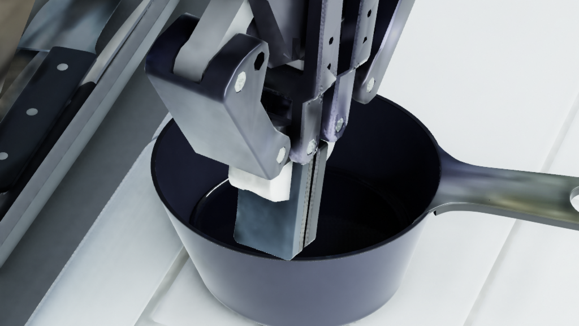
Prompt: Estimate the distance between the camera and point x=224, y=18.
Response: I'd say 58.3 centimeters.

Prompt: distance between point x=101, y=159 and point x=288, y=196?
Response: 40.8 centimeters or so.

Prompt: What depth does the camera see point x=101, y=159 at?
Response: The depth is 104.8 centimeters.

Prompt: Which of these is closer to the viewer: point x=77, y=190 or point x=288, y=196?
Response: The closer one is point x=288, y=196.

Prompt: Depth to point x=161, y=120, please.
Response: Approximately 106.6 centimeters.

Prompt: Point x=301, y=10 — depth?
Response: Looks like 60.7 centimeters.

Prompt: Tell me how far into the scene point x=221, y=77 sits, measured from the camera.
Response: 57.5 centimeters, roughly.

